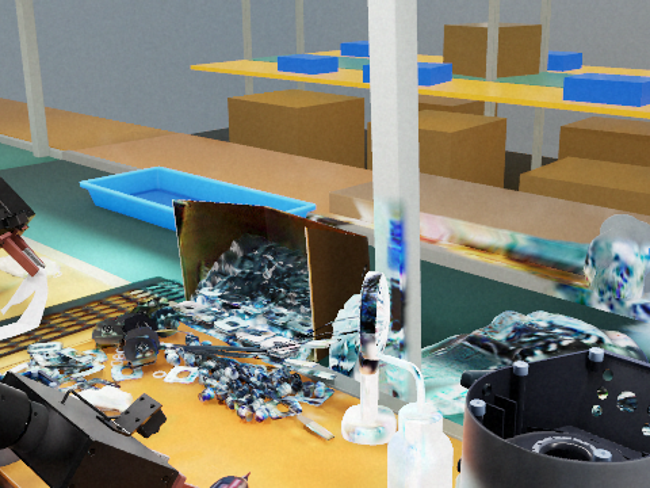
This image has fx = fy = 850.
> The housing seen at (526, 422) — depth? Roughly is fine.
0.5 meters
> Need the camera-distance difference: the white strip seen at (37, 286) minus pixel (76, 382). Roughly is fine.
0.2 meters
> Can you measure the white strip seen at (37, 286) to the white fan seen at (359, 423)? Roughly is fine.
0.6 meters
> From the camera, how far is pixel (528, 255)? Roughly is fine.
1.6 meters
